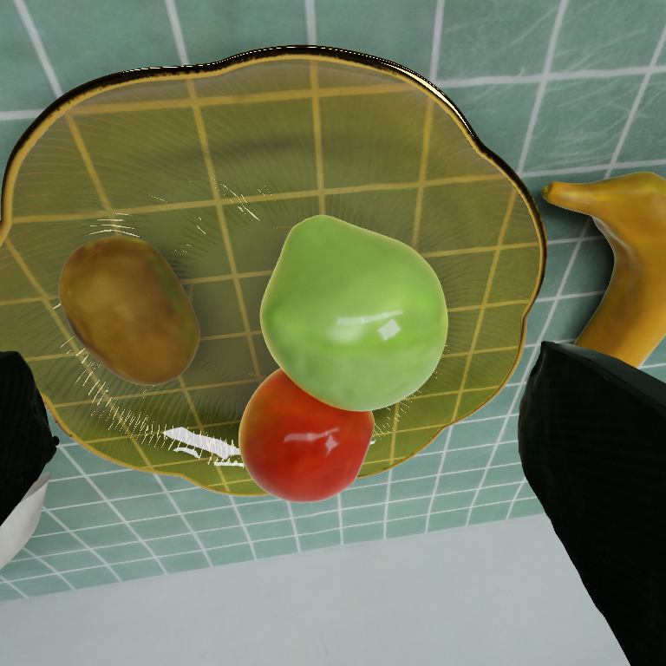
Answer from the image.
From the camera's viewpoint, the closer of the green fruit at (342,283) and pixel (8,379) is pixel (8,379).
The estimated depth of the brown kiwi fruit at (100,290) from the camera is 141 mm.
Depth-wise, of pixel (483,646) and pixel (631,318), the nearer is pixel (631,318).
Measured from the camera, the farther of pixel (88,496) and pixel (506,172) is pixel (88,496).
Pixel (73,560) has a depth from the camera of 368 mm.
